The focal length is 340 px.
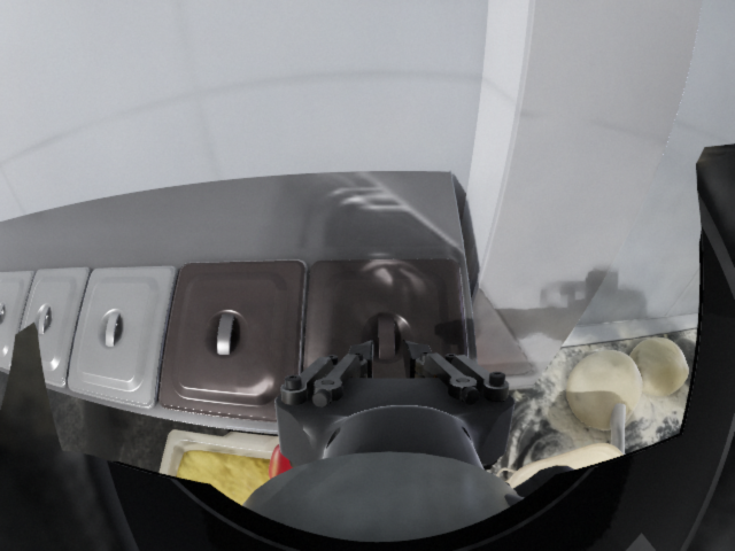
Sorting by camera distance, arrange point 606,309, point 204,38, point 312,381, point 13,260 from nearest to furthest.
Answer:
point 312,381 < point 204,38 < point 13,260 < point 606,309

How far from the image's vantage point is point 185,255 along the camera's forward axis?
37.7cm

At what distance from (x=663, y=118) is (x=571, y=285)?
233 mm

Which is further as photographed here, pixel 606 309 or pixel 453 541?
pixel 606 309

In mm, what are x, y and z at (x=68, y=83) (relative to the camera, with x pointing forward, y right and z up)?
(291, -424, 273)

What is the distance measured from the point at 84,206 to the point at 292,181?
1.262 feet

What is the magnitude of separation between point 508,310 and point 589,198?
0.592 feet

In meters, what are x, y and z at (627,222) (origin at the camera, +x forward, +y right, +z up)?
(0.304, 0.295, 0.061)

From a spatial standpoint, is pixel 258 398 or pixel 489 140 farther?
pixel 489 140

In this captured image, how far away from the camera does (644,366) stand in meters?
0.527

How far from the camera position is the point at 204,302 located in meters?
0.338

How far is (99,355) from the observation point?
1.026 ft

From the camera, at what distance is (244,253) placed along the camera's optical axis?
0.375 m

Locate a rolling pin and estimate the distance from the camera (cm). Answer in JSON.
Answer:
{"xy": [617, 434], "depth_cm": 44.1}

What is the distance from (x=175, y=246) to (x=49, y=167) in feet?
1.096

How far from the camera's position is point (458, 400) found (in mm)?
121

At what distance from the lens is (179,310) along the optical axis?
13.38 inches

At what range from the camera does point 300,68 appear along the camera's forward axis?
327 mm
